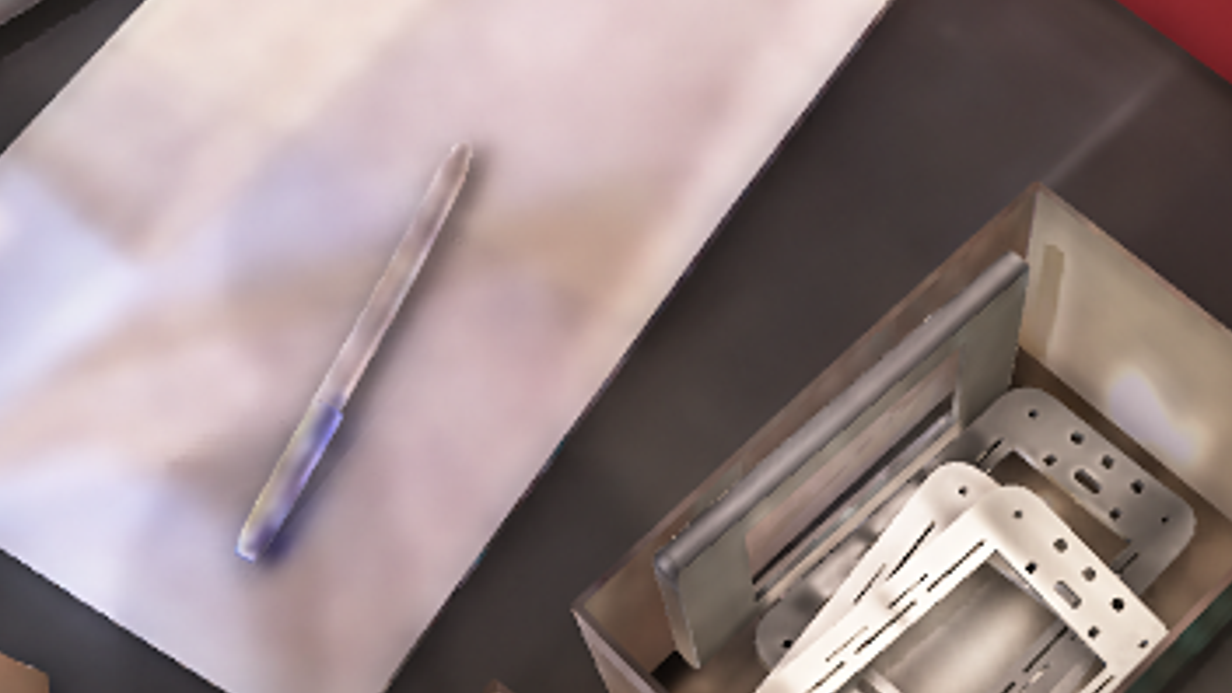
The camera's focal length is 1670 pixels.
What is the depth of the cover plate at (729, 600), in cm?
42.5
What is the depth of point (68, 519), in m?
0.474
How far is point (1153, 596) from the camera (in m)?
0.454
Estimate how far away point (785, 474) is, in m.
0.396
